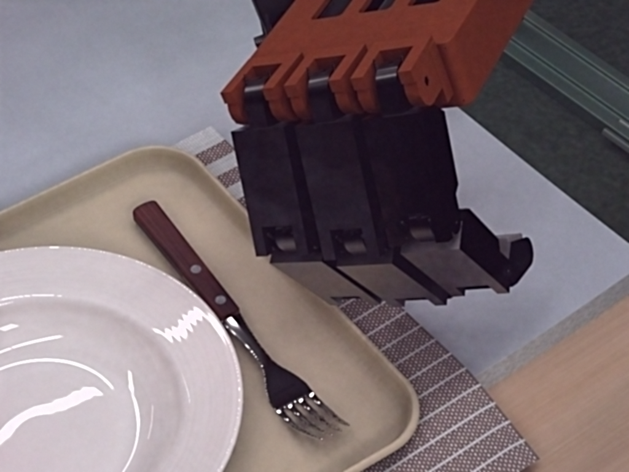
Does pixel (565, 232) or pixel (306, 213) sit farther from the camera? It's pixel (565, 232).
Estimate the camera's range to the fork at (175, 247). 38.0 in, roughly.
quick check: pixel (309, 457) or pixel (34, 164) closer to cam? That's pixel (309, 457).
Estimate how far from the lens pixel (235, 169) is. It's roughly 40.4 in from the lens.
